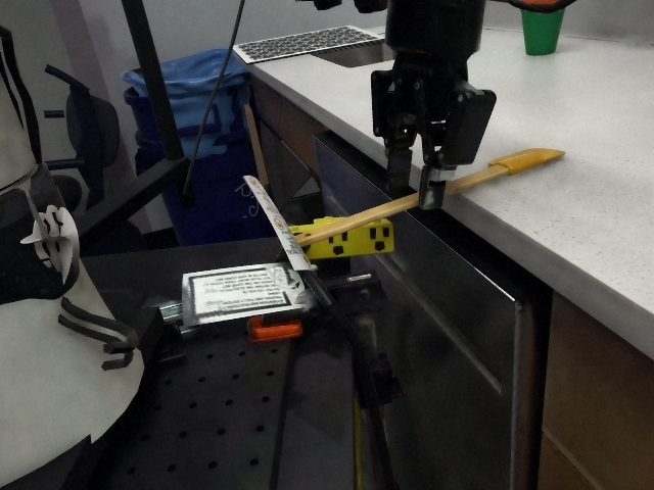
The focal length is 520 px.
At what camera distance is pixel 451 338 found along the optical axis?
0.571 metres

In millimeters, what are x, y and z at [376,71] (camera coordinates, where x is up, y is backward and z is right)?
(156, -471, 45)

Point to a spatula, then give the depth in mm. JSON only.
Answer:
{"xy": [507, 167], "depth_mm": 496}

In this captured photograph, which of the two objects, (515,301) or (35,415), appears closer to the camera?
(35,415)

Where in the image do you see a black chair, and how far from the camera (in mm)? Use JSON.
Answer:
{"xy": [99, 144], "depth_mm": 1901}

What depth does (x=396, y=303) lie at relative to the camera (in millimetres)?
725

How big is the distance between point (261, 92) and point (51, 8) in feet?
3.151

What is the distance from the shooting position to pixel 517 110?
688 millimetres

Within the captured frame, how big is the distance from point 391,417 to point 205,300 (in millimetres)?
658

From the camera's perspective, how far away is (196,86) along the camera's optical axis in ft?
5.020

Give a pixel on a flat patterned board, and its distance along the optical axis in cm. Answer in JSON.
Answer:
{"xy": [314, 45], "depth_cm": 148.6}

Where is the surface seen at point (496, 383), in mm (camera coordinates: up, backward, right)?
(-133, -502, 162)

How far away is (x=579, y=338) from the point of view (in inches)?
15.65

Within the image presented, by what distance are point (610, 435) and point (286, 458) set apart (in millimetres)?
247

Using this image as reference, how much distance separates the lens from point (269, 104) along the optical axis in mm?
1479

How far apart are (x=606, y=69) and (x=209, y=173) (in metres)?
1.222

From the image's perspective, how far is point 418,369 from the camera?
713mm

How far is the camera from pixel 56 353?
0.895 ft

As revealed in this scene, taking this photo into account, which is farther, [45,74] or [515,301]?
[45,74]

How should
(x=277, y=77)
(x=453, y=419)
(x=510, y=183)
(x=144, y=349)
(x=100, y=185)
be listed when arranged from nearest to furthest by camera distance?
(x=144, y=349)
(x=510, y=183)
(x=453, y=419)
(x=277, y=77)
(x=100, y=185)
